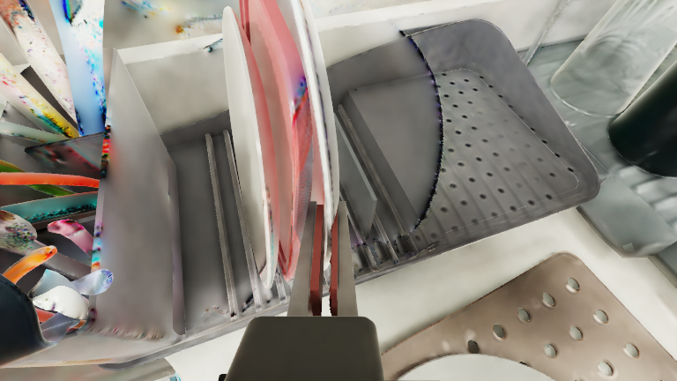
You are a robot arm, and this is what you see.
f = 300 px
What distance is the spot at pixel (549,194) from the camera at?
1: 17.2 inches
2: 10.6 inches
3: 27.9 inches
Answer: 2: 10.6 inches
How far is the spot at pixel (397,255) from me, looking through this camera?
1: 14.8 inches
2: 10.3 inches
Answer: 2: 10.3 inches
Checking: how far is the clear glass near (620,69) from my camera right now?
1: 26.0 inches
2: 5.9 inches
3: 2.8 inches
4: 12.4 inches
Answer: 4: 12.4 inches
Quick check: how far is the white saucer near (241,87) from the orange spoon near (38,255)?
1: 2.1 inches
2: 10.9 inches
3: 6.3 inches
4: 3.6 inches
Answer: 3: 6.3 inches
